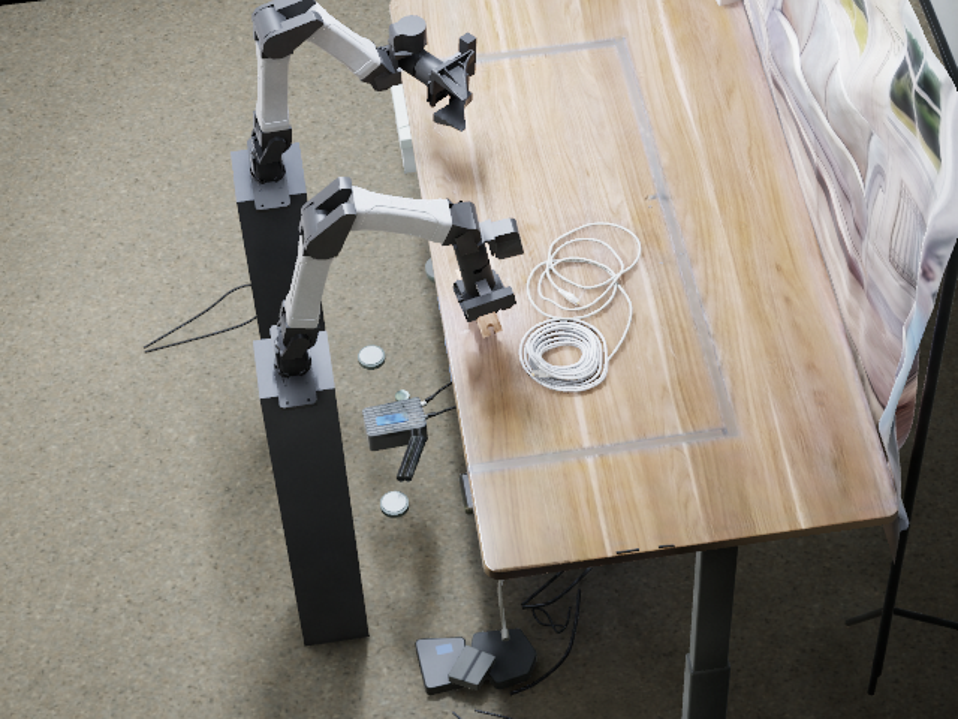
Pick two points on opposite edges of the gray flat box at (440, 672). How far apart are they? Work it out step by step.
Physical size ~ 12.2 cm
Edges: (439, 638), (442, 693)
Size in pixels = sqrt((442 - 439)**2 + (693 - 638)**2) = 55 px
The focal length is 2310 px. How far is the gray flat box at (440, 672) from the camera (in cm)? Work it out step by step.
Depth = focal length * physical size / size in pixels = 2310 * 12.2 / 55 = 512.4 cm
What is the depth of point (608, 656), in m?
4.902
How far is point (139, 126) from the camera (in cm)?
593.9
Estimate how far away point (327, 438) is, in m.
4.389
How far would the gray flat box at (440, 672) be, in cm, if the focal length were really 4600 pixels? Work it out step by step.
Depth = focal length * physical size / size in pixels = 4600 * 12.2 / 55 = 1020.4 cm
